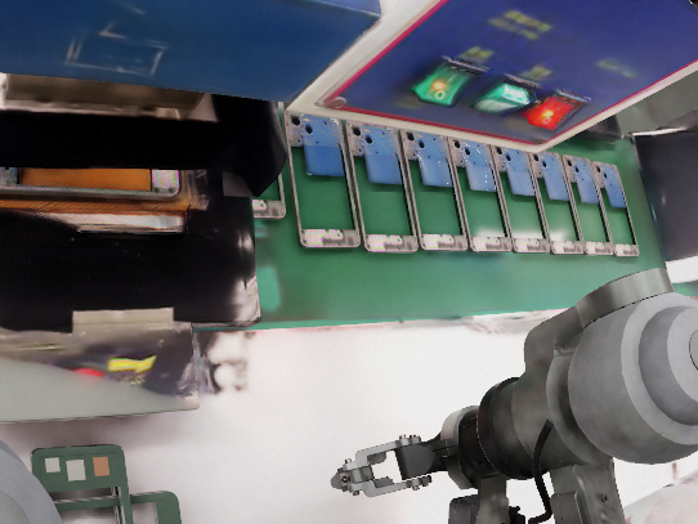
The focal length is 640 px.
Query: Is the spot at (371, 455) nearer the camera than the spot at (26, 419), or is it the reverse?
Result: spot at (26, 419)
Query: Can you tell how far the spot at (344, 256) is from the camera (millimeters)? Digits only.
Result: 711
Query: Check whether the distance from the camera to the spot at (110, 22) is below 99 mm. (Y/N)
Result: N
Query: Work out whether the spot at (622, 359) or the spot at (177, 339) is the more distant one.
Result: spot at (177, 339)
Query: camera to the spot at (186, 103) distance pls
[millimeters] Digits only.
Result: 331
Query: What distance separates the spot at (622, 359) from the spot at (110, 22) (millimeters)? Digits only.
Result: 272
